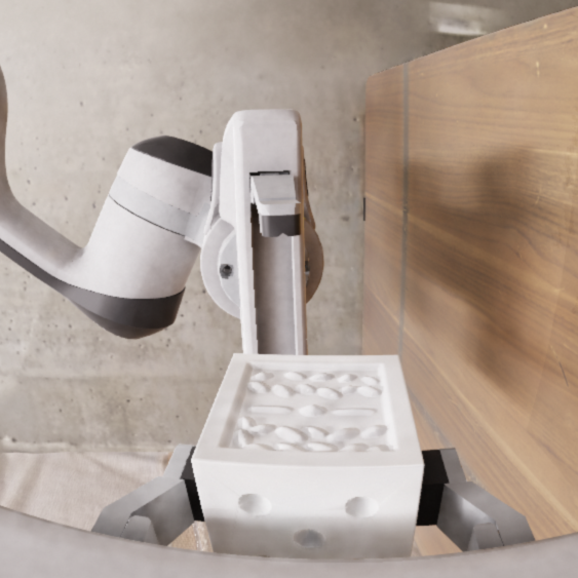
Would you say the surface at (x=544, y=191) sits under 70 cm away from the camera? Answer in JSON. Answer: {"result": true}
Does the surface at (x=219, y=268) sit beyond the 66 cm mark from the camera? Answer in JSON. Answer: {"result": false}
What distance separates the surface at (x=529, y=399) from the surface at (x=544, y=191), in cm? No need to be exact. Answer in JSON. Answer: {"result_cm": 18}
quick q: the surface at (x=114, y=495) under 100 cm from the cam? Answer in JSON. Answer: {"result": true}
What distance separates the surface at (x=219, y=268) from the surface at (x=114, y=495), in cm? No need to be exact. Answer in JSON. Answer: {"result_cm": 73}
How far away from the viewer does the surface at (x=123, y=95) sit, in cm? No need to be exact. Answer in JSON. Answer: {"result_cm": 78}
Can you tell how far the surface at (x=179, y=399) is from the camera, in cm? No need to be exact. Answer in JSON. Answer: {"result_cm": 99}
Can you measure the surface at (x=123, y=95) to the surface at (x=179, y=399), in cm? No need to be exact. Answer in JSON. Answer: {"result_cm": 61}
